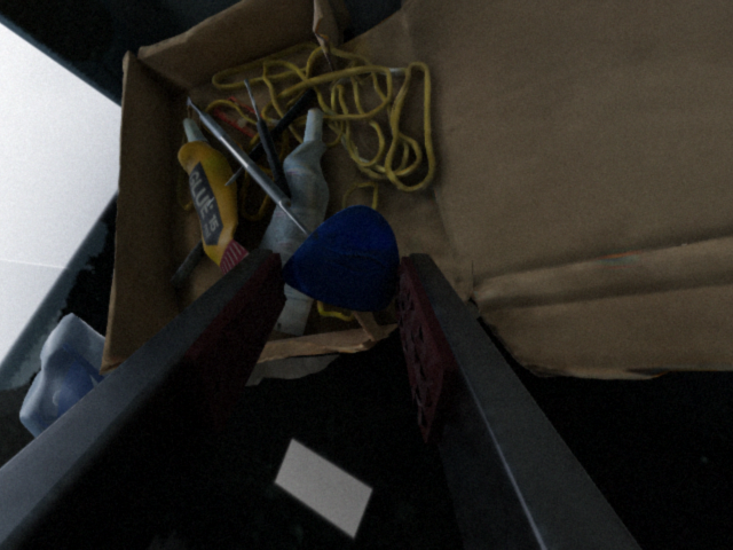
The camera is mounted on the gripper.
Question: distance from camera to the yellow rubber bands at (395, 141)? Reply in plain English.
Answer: Relative to the camera, the yellow rubber bands at (395, 141) sits at a depth of 121 mm.

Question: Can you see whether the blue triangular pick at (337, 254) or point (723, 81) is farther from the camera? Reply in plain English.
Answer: For the blue triangular pick at (337, 254) versus point (723, 81), the deeper object is point (723, 81).

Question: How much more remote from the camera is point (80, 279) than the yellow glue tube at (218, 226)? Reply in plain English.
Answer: The depth gap between the yellow glue tube at (218, 226) and the farther point (80, 279) is 44 mm.

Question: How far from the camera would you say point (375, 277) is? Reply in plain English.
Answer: Point (375, 277) is at a depth of 70 mm.

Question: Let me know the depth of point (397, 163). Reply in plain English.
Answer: The z-distance from the camera to point (397, 163) is 126 mm.

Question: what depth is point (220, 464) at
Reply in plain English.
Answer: The range from the camera to point (220, 464) is 125 mm.

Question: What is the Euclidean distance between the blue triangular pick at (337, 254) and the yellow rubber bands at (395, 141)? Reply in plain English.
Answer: The vector from the blue triangular pick at (337, 254) to the yellow rubber bands at (395, 141) has a length of 81 mm.

